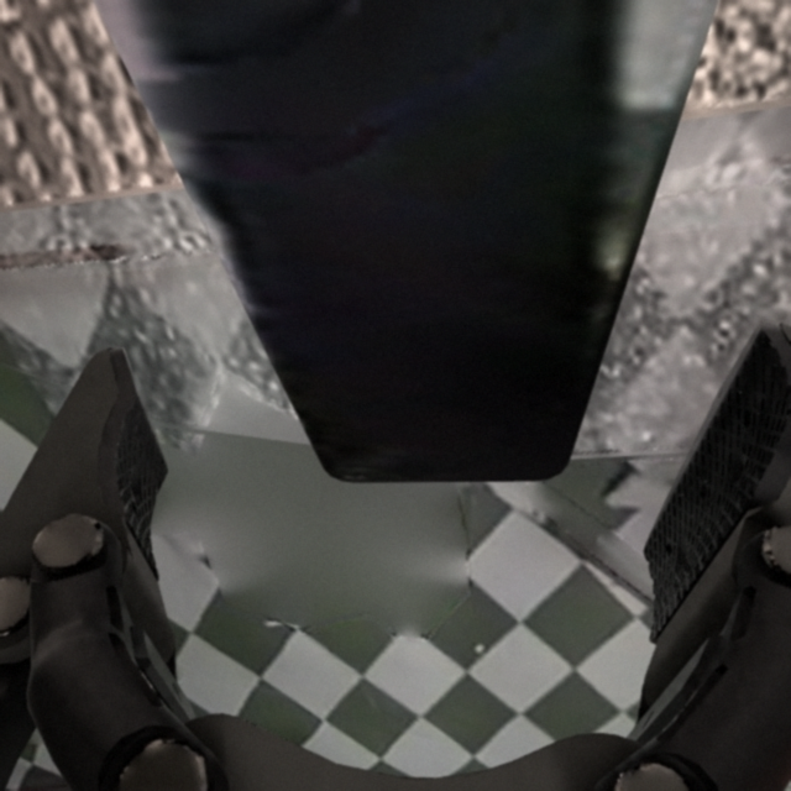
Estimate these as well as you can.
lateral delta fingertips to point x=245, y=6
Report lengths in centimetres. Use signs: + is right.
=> -2.7
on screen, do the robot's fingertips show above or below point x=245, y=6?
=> below
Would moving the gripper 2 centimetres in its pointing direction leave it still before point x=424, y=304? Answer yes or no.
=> no
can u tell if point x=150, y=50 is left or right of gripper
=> left
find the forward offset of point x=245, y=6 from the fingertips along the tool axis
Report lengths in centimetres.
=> 0.9
